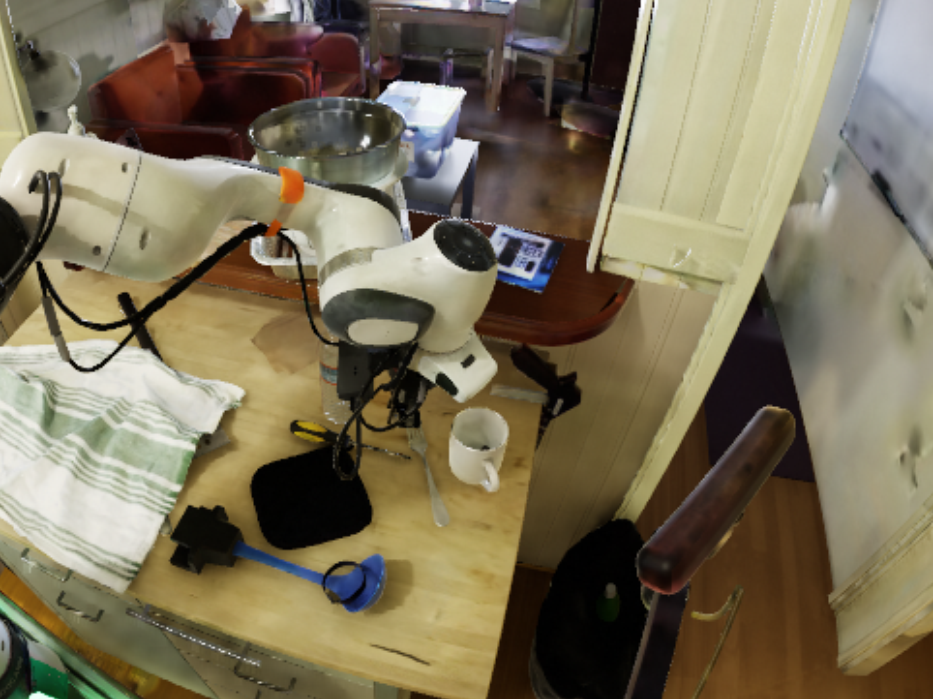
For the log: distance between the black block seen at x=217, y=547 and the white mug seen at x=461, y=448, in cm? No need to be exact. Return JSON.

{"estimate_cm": 36}

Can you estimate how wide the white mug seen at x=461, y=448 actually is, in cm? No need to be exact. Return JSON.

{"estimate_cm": 8}

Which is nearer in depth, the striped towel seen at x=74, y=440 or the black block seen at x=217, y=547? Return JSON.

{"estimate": "black block"}

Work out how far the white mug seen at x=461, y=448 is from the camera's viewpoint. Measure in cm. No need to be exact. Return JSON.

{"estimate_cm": 87}

